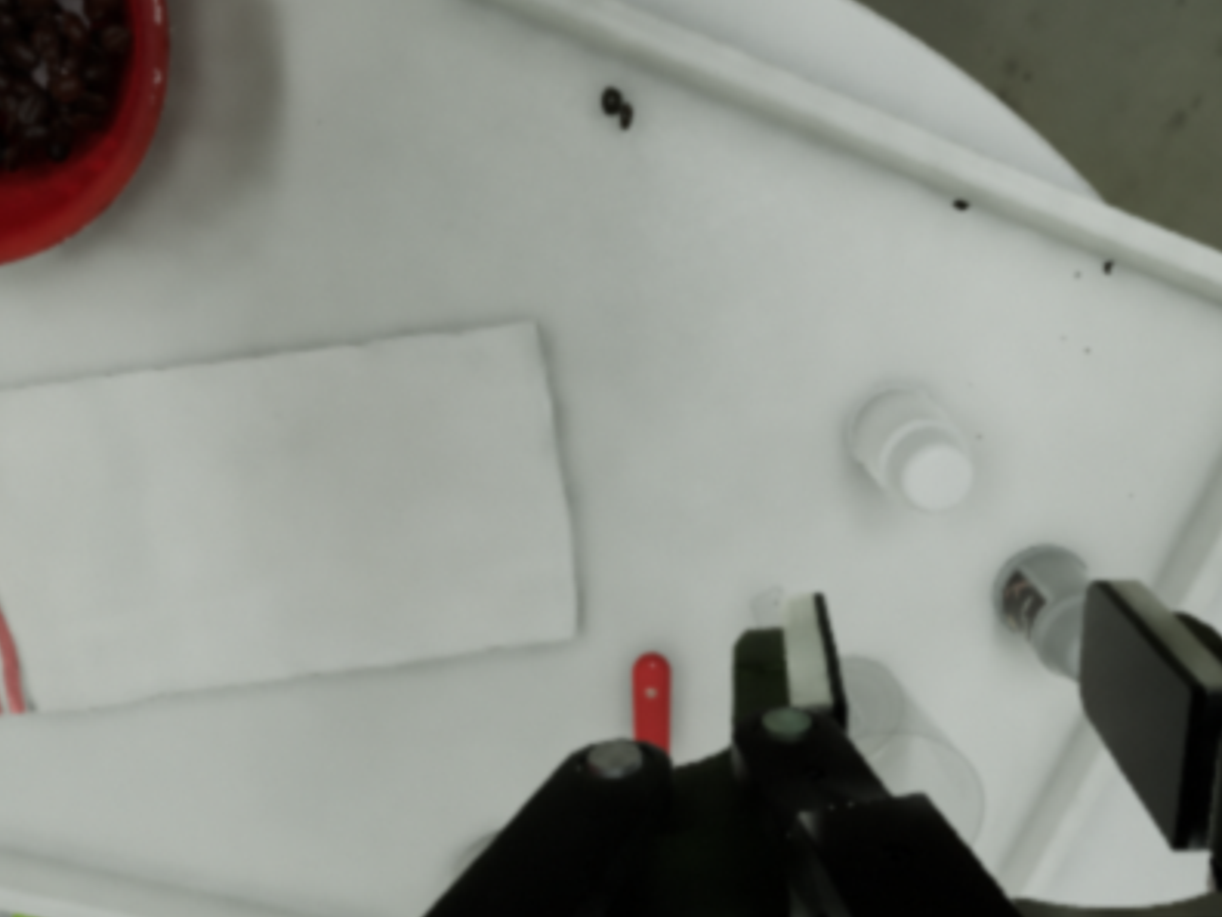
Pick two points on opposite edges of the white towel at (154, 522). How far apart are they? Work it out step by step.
Physical size ≈ 14.3 cm
Edge pixels: (135, 370), (177, 694)
Size in the image = √((177 − 135)² + (694 − 370)²) = 327 px
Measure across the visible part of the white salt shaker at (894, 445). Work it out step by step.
Physical size ≈ 3.7 cm
Edge pixels: (867, 468), (940, 408)
Size in the image = √((940 − 867)² + (468 − 408)²) = 94 px
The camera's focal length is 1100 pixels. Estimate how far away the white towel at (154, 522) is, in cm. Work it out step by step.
Depth = focal length × physical size / size in the image = 1100 × 14.3 / 327 = 48.1 cm
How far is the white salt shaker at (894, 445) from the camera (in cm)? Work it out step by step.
Depth = focal length × physical size / size in the image = 1100 × 3.7 / 94 = 43.3 cm
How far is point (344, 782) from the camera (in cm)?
51.1
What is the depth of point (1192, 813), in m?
0.130
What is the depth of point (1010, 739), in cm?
53.5
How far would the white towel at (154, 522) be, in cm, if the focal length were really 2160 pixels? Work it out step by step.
Depth = focal length × physical size / size in the image = 2160 × 14.3 / 327 = 94.5 cm
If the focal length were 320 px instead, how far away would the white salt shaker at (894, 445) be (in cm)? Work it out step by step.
Depth = focal length × physical size / size in the image = 320 × 3.7 / 94 = 12.6 cm
